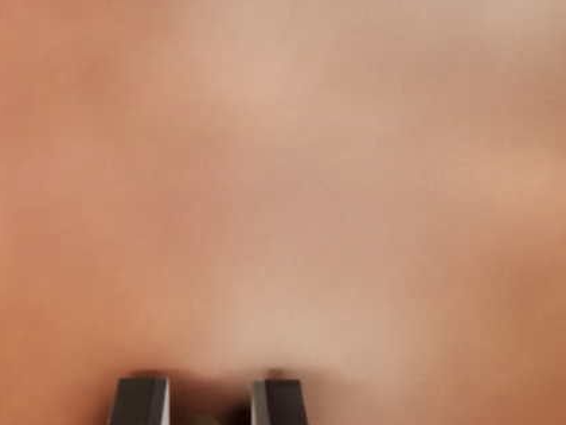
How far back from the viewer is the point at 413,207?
0.495ft

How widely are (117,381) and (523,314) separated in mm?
61

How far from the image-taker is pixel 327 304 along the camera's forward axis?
15.3 centimetres

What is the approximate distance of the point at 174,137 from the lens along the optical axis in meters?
0.142

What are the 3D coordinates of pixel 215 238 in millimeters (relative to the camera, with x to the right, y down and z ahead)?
(-10, 4, 147)

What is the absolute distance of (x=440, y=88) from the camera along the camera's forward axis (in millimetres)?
147

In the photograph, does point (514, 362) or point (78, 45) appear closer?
point (78, 45)

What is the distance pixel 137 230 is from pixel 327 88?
0.108 ft

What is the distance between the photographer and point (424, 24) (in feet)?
0.472

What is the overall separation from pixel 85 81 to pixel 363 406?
6.4 centimetres

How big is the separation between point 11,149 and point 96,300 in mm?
25

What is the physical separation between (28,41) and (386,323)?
0.214ft

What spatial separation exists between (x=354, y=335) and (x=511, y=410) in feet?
0.092

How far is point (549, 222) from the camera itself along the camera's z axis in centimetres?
15.5

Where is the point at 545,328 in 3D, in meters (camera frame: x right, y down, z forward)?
(0.039, 0.017, 0.160)

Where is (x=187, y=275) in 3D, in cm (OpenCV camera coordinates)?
(-1.4, 0.9, 14.8)

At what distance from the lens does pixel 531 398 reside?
163 mm

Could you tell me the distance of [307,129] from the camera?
14.5 centimetres

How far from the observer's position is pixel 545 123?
151mm
